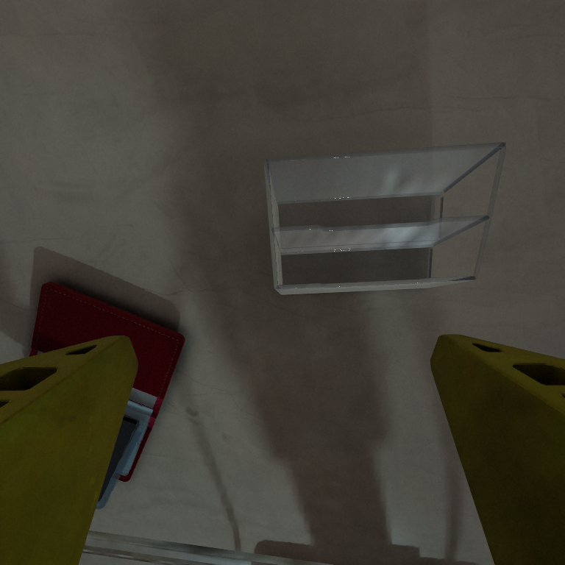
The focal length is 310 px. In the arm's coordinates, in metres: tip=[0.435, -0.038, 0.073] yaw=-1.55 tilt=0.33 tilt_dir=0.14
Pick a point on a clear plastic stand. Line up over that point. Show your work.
Clear plastic stand: at (333, 243)
Going straight down, the gripper lands at: (287, 289)
Gap right in the picture ~ 0.025 m
Gap up in the picture ~ 0.022 m
Picture right, in the arm's axes = (cos(yaw), sin(yaw)) = (cos(-1.55), sin(-1.55)) = (0.021, -1.000)
Picture up, in the arm's axes = (-sin(yaw), cos(yaw)) = (1.000, 0.021)
Move = gap right * picture right + gap up * picture up = 0.025 * (0.021, -1.000) + 0.022 * (1.000, 0.021) = (0.023, -0.025) m
Goal = tip + move = (0.435, -0.038) + (0.023, -0.025) = (0.458, -0.063) m
Distance to move = sqrt(0.023**2 + (-0.025)**2) = 0.034 m
Lined up before the move (within 0.02 m)? 0.034 >= 0.02, so no
